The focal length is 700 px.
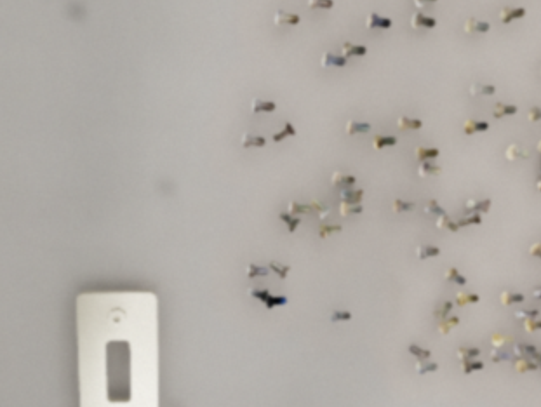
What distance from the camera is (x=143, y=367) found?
19.3 centimetres

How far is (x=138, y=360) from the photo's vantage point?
192 millimetres

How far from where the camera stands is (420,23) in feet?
0.632

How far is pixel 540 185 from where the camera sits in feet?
0.680

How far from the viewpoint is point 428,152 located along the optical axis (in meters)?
0.199

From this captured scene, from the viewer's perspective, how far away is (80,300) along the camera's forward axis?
0.187 metres
